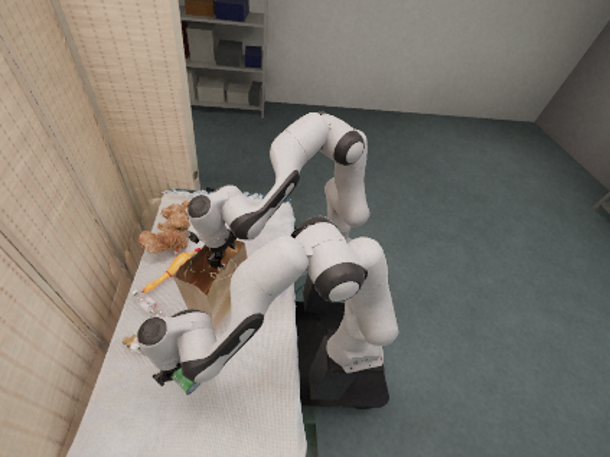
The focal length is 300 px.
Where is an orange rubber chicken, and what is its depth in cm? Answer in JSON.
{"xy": [182, 255], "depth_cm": 136.1}
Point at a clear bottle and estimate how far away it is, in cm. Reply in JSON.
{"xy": [149, 307], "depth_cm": 120.4}
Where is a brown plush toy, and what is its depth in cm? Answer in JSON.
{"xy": [176, 219], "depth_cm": 136.4}
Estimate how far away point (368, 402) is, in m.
1.641
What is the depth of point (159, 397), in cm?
104.8
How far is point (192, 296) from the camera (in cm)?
107.3
